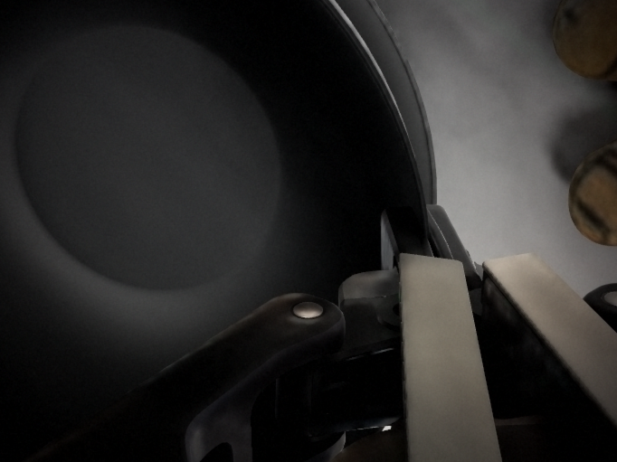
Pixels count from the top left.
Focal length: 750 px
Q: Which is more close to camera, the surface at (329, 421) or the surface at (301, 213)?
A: the surface at (329, 421)
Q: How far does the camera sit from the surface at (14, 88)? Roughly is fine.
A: 9 inches
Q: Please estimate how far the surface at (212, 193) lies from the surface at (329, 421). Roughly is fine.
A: 5 inches
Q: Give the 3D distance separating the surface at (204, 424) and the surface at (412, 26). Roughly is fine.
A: 7 inches
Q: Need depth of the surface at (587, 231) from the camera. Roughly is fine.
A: 9 inches
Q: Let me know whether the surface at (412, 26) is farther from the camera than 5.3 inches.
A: yes
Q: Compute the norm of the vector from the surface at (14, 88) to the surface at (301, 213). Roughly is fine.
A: 4 inches
